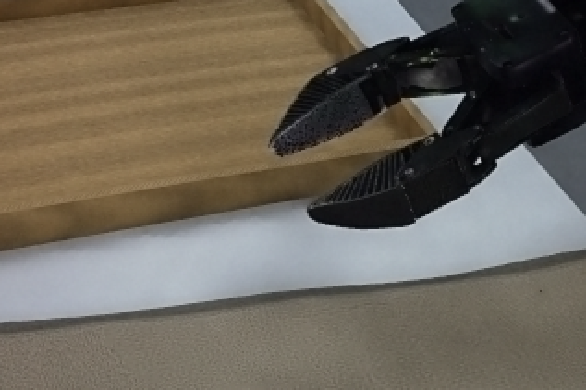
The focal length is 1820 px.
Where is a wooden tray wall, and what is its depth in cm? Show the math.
Location: (204, 198)
Opposite edges: (156, 179), (163, 223)
Apparent span = √((163 - 156)² + (223 - 179)²) = 45 px
Actual span ≈ 2.7 cm
Distance from the camera = focal length × actual span / apparent span = 1820 × 2.7 / 45 = 109.2 cm
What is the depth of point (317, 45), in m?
1.239
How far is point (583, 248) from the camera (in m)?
1.071
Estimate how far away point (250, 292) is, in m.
1.001
